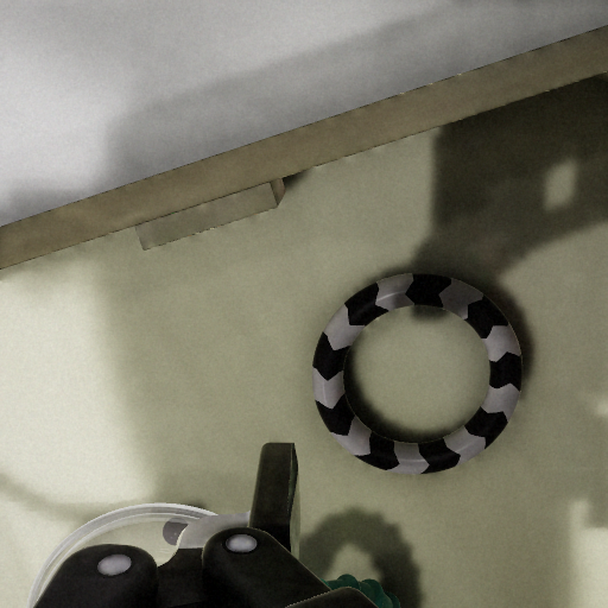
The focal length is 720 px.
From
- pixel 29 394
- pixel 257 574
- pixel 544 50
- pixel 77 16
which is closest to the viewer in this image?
pixel 257 574

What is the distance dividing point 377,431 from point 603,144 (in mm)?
103

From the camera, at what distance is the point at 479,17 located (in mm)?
193

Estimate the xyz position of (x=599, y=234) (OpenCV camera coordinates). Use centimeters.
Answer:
(8.2, -1.9, 20.1)

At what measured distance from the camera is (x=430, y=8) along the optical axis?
19.3cm

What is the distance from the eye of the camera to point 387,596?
0.216m

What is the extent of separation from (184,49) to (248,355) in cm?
8.7

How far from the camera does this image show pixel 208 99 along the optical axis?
19.9cm

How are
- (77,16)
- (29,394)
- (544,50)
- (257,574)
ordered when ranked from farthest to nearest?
(29,394)
(77,16)
(544,50)
(257,574)

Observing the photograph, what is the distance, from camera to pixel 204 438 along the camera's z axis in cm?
21.7

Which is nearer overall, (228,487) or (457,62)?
(457,62)

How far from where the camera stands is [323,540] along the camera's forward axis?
0.734 feet

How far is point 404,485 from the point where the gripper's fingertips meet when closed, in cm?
5.8

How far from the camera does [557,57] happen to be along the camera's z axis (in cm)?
14.4

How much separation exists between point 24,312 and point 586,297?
0.530ft

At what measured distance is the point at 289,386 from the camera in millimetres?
213

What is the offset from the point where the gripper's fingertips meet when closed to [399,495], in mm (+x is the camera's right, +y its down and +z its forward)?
(-5, 21, 56)

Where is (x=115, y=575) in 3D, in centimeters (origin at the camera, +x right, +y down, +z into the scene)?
(-2.7, 3.8, 10.2)

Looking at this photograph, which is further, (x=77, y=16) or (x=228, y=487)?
(x=228, y=487)

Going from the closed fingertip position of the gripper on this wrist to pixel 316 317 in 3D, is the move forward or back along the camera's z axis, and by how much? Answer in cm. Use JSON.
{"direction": "forward", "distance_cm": 4.4}

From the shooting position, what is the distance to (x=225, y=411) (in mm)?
215

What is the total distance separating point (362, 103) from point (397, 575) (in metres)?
0.143

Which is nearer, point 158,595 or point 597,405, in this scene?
point 158,595

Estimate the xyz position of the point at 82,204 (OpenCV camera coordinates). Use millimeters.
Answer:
(-47, -21, 152)

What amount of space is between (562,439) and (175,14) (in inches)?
6.46

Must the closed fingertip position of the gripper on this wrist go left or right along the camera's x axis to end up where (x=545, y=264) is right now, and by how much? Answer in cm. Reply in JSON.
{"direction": "right", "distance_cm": 3.4}
